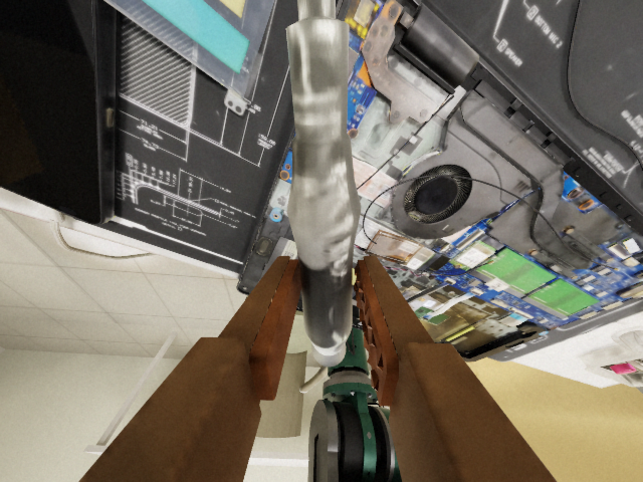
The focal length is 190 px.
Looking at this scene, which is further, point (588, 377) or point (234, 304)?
point (234, 304)

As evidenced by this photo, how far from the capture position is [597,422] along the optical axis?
0.77m

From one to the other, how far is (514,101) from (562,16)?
0.04m

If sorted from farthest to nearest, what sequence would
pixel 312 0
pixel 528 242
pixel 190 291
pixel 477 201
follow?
pixel 190 291 > pixel 528 242 > pixel 477 201 > pixel 312 0

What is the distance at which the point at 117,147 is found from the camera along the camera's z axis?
12.6cm

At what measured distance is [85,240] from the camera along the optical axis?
123.4 centimetres

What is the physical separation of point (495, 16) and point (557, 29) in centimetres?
3.2

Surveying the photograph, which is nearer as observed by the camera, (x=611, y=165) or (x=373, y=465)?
(x=611, y=165)

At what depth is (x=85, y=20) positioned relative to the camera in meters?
0.08

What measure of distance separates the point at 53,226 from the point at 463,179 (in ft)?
1.04

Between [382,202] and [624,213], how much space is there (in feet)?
0.56

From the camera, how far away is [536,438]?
0.70 metres

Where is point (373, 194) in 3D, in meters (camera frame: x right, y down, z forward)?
(0.036, -0.032, 0.129)

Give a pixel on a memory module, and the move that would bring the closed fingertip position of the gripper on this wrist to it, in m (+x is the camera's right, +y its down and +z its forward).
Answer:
(564, 293), offset (0.234, 0.040, 0.117)

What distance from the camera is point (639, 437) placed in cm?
74.6

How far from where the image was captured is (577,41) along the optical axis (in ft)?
0.31

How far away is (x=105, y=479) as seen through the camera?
1.6 centimetres

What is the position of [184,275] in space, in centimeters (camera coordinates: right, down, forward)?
(-104.9, 26.5, 142.4)
